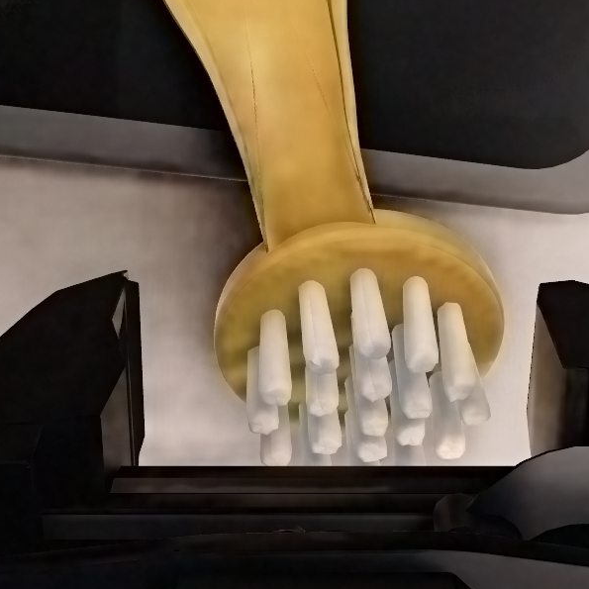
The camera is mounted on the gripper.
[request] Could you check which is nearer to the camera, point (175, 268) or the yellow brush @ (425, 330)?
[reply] yellow brush @ (425, 330)
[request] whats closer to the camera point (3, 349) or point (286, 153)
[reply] point (3, 349)
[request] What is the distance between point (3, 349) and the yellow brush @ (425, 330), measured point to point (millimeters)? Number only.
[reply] 52
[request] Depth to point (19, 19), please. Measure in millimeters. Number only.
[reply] 179
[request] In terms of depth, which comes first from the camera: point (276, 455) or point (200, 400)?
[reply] point (276, 455)
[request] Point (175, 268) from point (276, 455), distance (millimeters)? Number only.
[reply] 36
